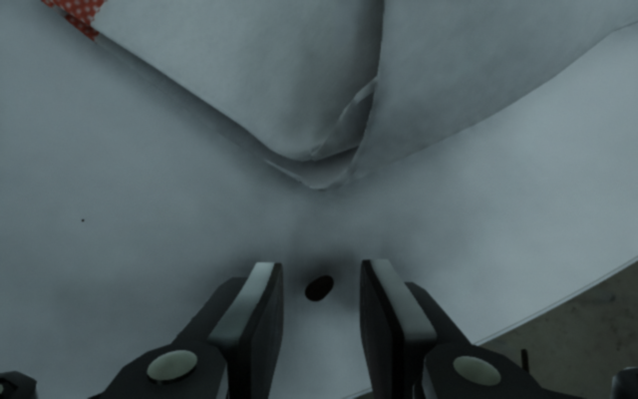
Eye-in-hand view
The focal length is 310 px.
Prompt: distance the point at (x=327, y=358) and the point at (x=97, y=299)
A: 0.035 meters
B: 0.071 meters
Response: B

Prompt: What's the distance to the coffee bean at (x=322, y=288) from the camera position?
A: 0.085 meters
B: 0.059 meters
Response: A

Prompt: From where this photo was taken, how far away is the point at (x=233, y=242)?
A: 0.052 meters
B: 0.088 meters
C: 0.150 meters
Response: B

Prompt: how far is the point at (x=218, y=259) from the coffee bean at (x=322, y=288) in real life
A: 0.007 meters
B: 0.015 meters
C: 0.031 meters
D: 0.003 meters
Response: C

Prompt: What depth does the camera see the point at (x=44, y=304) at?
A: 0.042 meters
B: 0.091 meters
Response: B

